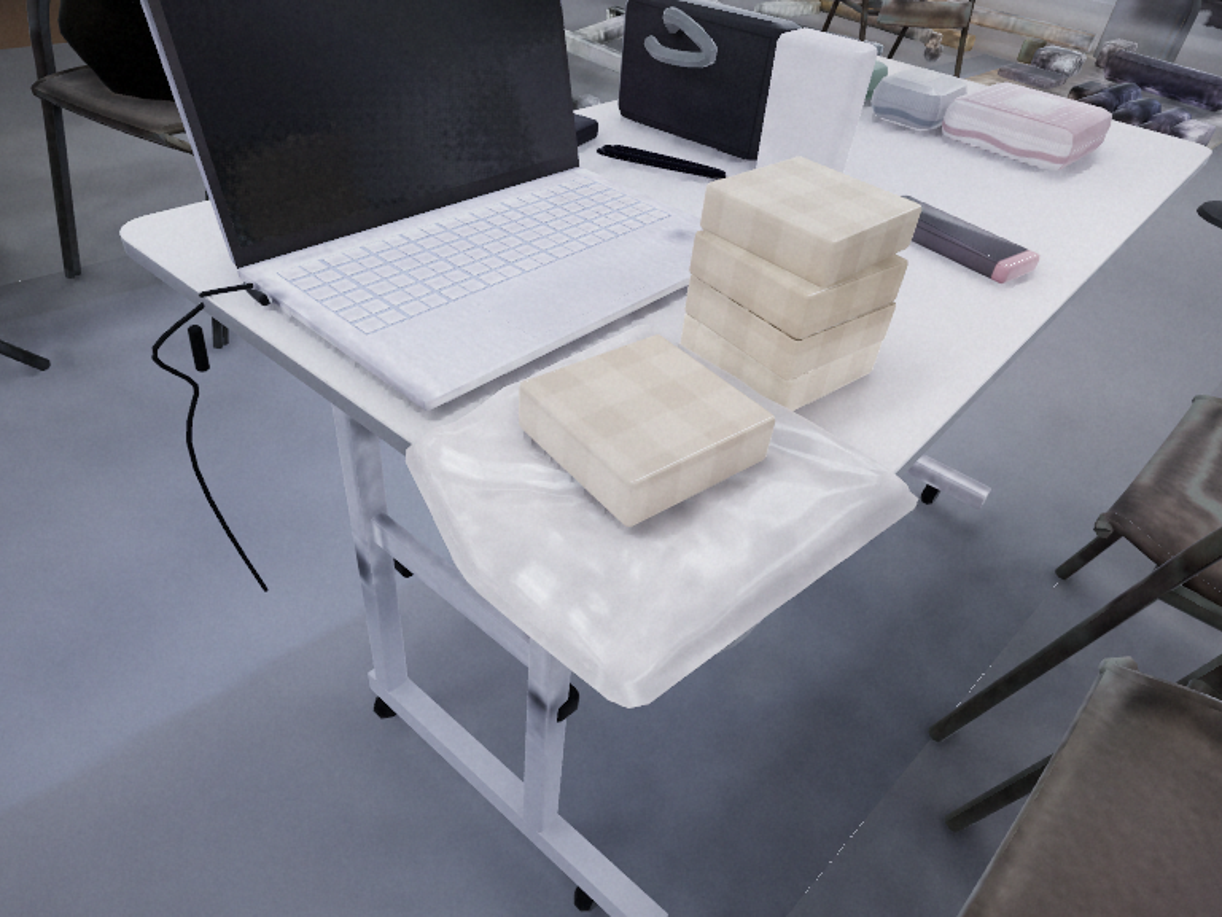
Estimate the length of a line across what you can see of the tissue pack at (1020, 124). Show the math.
Physical span ≈ 19.7 cm
Opposite edges: (948, 105), (1099, 145)
Span in pixels = √((1099 - 948)² + (145 - 105)²) = 156 px
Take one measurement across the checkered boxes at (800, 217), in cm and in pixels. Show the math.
Physical span ≈ 12.3 cm
Opposite edges: (711, 182), (892, 254)
Span in pixels = √((892 - 711)² + (254 - 182)²) = 195 px
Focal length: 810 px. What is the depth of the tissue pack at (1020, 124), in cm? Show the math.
Depth = focal length · physical span / span in pixels = 810 · 19.7 / 156 = 102.3 cm
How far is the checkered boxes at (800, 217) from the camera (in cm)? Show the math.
Depth = focal length · physical span / span in pixels = 810 · 12.3 / 195 = 51.1 cm
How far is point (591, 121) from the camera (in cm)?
89.3
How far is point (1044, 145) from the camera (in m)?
0.959
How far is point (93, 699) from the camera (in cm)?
107.1
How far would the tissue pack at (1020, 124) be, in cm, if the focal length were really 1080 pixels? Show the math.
Depth = focal length · physical span / span in pixels = 1080 · 19.7 / 156 = 136.4 cm
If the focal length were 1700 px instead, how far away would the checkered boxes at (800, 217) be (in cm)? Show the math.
Depth = focal length · physical span / span in pixels = 1700 · 12.3 / 195 = 107.2 cm
